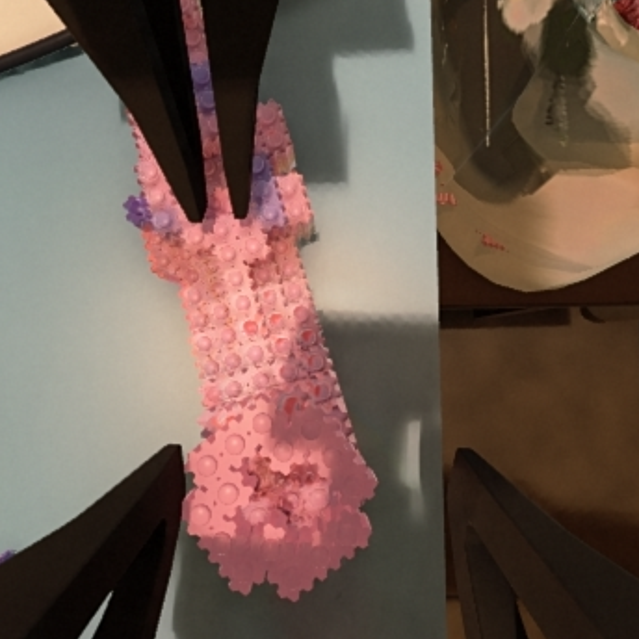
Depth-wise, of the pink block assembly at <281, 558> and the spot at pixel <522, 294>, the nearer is the pink block assembly at <281, 558>.
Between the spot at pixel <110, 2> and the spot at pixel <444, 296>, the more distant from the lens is the spot at pixel <444, 296>.
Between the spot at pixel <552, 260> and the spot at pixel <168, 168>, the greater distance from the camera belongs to the spot at pixel <552, 260>.
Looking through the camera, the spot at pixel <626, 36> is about 0.16 meters away.
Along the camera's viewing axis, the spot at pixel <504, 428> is 0.93 meters out.
